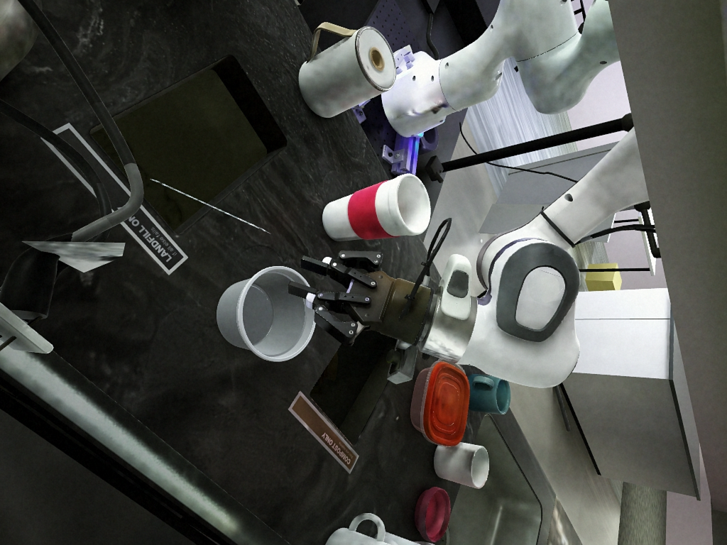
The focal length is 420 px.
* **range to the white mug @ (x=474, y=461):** 89.4 centimeters
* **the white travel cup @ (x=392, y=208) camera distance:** 58.3 centimeters
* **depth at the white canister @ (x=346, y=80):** 62.1 centimeters
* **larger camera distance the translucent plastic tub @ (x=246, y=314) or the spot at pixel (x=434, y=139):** the spot at pixel (x=434, y=139)
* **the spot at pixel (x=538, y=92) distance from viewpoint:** 78.6 centimeters
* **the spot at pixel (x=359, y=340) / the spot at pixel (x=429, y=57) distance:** 68.1 centimeters
